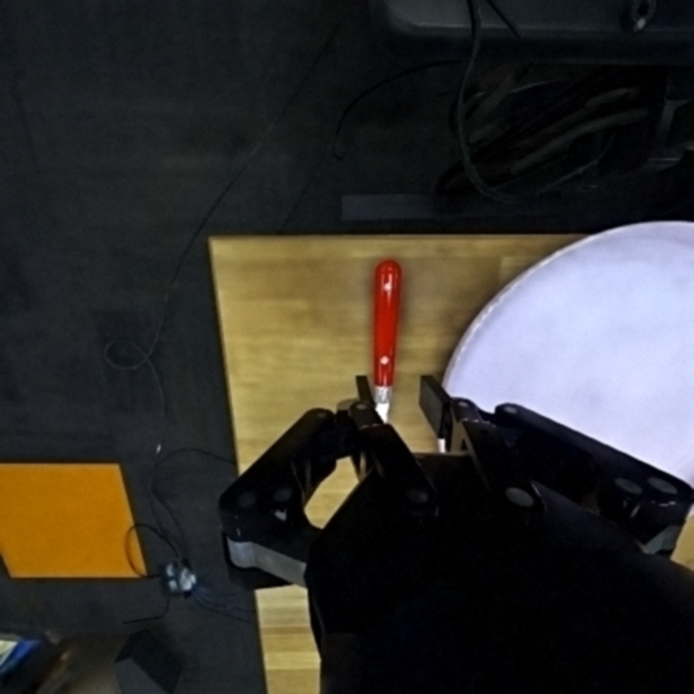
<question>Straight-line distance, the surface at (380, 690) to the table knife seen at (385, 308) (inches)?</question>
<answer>6.2 in</answer>
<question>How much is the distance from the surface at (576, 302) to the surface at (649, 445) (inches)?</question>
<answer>5.5 in</answer>
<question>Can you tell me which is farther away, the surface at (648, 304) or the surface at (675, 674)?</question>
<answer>the surface at (648, 304)</answer>
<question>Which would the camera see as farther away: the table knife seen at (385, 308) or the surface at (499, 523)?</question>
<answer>the table knife seen at (385, 308)</answer>
